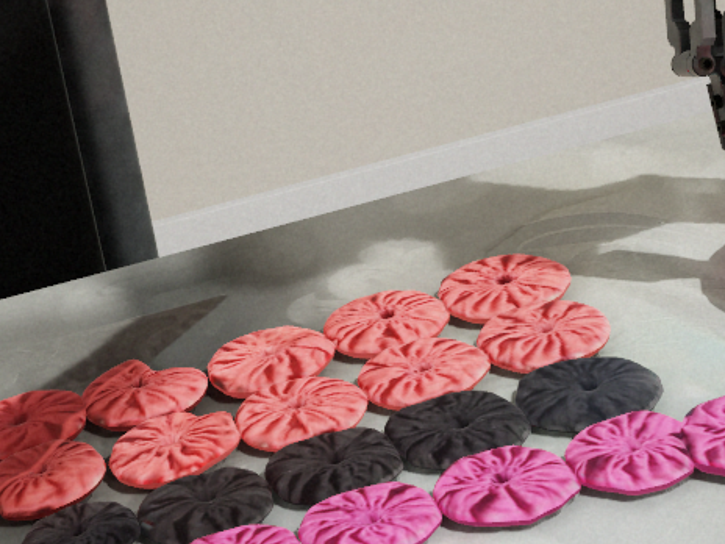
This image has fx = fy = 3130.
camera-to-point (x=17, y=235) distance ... 143 cm
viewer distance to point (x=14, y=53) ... 138 cm
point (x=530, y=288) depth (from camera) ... 121 cm
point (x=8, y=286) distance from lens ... 145 cm
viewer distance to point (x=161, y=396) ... 118 cm
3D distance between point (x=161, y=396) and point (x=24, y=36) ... 26 cm
